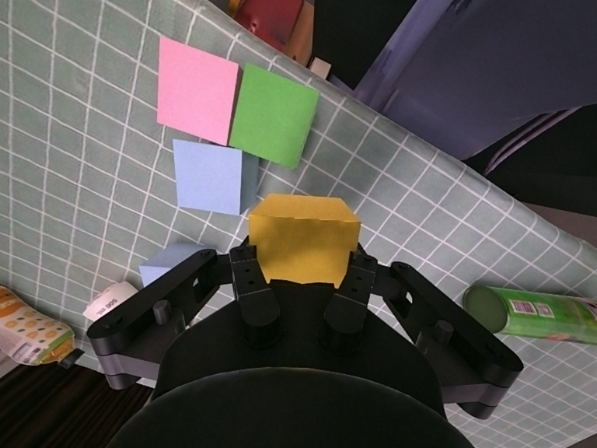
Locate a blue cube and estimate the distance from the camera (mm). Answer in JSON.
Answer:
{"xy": [218, 184], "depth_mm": 194}

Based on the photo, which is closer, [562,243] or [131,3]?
[131,3]

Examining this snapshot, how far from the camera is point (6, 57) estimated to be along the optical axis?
22.3cm

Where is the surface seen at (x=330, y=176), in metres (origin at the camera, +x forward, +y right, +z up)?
(0.257, 0.045, 0.066)

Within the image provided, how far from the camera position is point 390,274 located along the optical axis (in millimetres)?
104

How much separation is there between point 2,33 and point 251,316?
44.8 cm

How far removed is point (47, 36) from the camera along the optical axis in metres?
0.215

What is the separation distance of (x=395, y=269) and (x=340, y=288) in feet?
0.143

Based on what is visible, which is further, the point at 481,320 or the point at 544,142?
the point at 544,142

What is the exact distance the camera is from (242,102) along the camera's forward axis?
17.0 cm

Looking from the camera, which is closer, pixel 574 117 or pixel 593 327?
pixel 593 327

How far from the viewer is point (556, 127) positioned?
35.2 cm

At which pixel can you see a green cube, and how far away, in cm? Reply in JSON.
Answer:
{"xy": [274, 137], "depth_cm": 17.8}

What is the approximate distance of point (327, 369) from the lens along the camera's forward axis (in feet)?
0.168

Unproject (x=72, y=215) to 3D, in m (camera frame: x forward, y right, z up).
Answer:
(0.292, -0.361, 0.013)

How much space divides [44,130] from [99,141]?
0.248ft

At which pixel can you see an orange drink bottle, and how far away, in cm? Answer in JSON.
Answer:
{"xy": [52, 337], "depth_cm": 33.6}

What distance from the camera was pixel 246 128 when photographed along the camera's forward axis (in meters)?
0.177

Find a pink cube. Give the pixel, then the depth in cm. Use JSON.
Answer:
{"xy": [199, 100], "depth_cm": 17.0}

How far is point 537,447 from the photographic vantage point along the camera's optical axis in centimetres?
45.3

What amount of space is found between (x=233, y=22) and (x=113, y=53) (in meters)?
0.149
